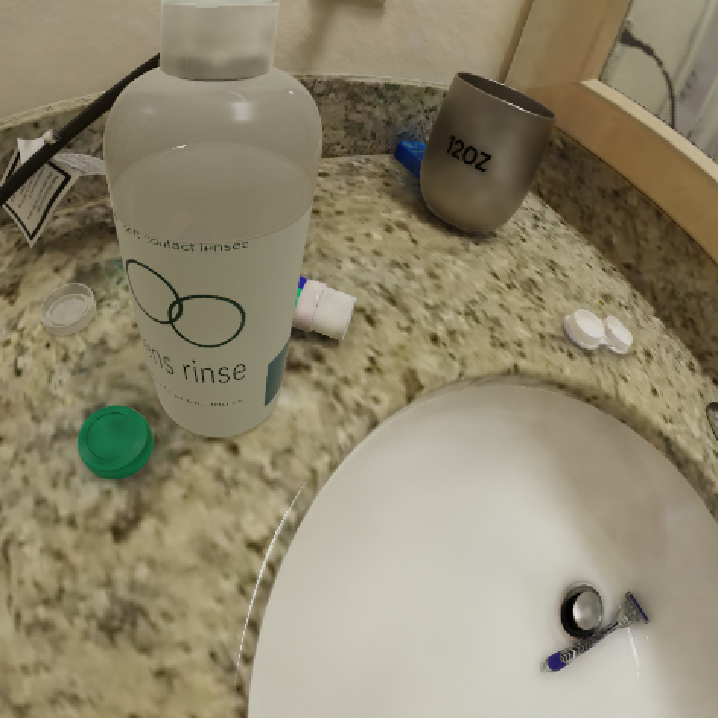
The metal cup at column 475, row 128 — depth? Give it in cm. Answer in JSON.
Answer: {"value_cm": 23.5}
Compute the depth of the spot at column 408, row 46 in camera coordinates. Give it in cm. Answer in JSON.
Answer: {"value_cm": 29.4}
What's nearer the camera in this picture, the translucent bottle at column 227, row 251 or the black power cord at column 41, row 154? Answer in JSON.
Answer: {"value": "translucent bottle"}
Give me the range from the camera to the spot at column 600, row 694. Give it in cm. Answer in JSON.
Answer: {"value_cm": 23.8}
Estimate depth: the spot at column 709, row 597. Give it in cm. Answer in JSON.
Answer: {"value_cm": 22.7}
Find the distance between the spot at column 549, row 695 and the camera. Give it in cm. Answer in JSON.
Answer: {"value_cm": 23.4}
